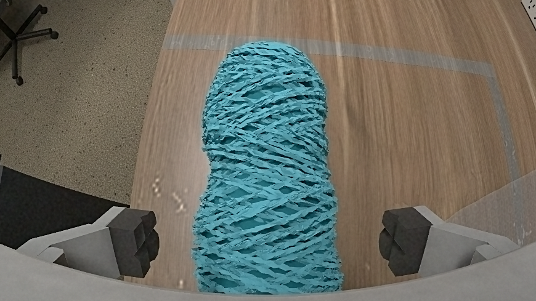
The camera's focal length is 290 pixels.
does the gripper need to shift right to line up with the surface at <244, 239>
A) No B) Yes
A) No
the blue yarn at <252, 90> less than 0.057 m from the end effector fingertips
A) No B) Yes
A) No
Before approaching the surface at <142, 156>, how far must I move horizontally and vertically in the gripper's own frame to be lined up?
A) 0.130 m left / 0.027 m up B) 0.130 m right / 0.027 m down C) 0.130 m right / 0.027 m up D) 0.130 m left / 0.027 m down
D) 0.130 m left / 0.027 m down
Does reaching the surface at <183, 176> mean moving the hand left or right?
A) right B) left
B) left
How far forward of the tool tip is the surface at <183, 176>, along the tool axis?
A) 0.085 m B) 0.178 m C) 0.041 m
B) 0.178 m
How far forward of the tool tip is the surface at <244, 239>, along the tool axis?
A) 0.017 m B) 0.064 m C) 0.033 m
B) 0.064 m
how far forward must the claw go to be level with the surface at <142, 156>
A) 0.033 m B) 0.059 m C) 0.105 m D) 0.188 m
D) 0.188 m
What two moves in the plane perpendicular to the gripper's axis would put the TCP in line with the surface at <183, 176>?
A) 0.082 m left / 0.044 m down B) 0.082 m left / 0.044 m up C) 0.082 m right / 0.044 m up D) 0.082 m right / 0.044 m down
A) 0.082 m left / 0.044 m down
